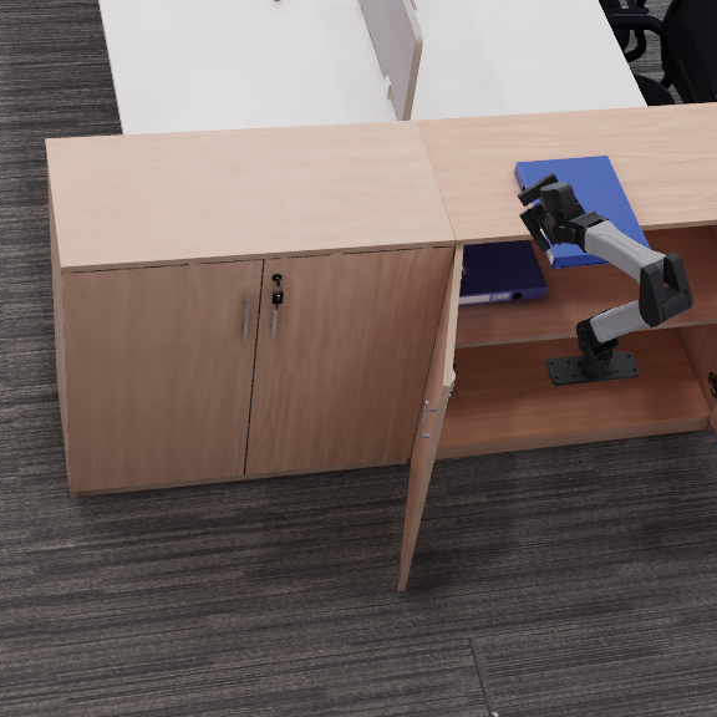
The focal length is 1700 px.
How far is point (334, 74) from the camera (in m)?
4.469
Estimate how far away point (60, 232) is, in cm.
376.9
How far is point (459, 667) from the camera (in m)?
4.213
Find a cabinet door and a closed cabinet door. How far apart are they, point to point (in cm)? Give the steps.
Cabinet door: pixel (426, 451), depth ~ 390.9 cm
Closed cabinet door: pixel (177, 423), depth ~ 421.0 cm
Difference across the image ~ 61.8 cm
Depth difference = 421.0 - 390.9 = 30.1 cm
Distance = sqrt(difference across the image**2 + depth difference**2) = sqrt(61.8**2 + 30.1**2) = 68.7 cm
